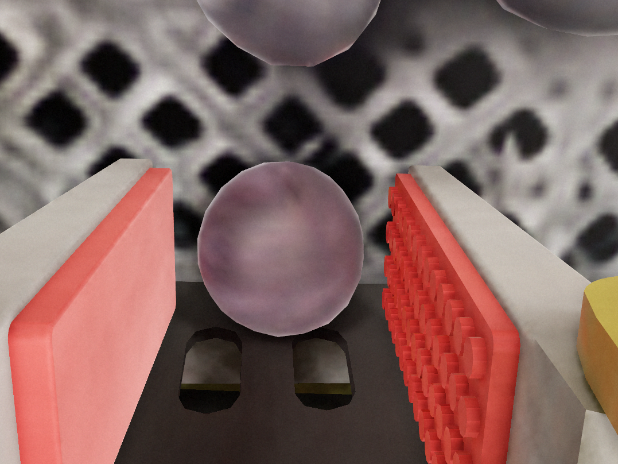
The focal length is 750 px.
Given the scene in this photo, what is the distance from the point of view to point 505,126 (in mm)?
120

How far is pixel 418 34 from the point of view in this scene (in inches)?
4.47

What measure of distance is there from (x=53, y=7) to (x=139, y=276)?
0.050 m

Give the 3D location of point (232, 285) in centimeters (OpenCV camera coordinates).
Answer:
(-1.1, 0.8, 10.5)

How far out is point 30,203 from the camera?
0.125 metres

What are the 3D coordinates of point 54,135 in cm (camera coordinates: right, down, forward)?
(-4.0, -1.5, 12.0)

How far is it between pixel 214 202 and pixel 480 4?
0.049m

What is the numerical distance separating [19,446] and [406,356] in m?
0.048

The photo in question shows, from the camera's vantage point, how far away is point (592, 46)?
0.115 m

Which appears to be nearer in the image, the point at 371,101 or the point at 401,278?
the point at 401,278

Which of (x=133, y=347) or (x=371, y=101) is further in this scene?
(x=371, y=101)

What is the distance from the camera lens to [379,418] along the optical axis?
4.04 inches

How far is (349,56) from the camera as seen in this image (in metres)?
0.115

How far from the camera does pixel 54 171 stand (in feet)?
0.402

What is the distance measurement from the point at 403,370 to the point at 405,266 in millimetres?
13

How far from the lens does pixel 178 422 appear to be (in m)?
0.101
